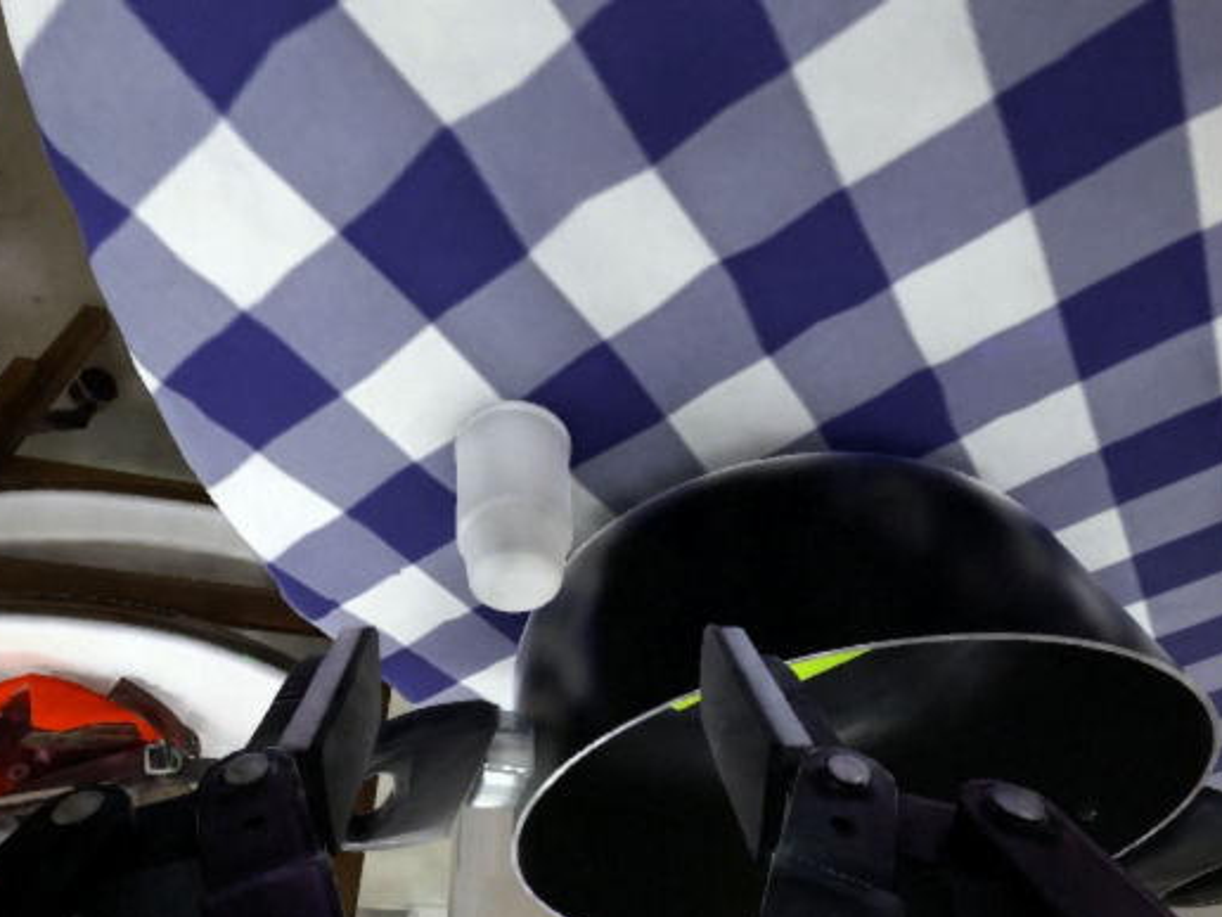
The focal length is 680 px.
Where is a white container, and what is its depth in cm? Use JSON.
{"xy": [524, 536], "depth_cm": 20.4}
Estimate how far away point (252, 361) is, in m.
0.235
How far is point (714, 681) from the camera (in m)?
0.121
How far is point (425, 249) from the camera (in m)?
0.213
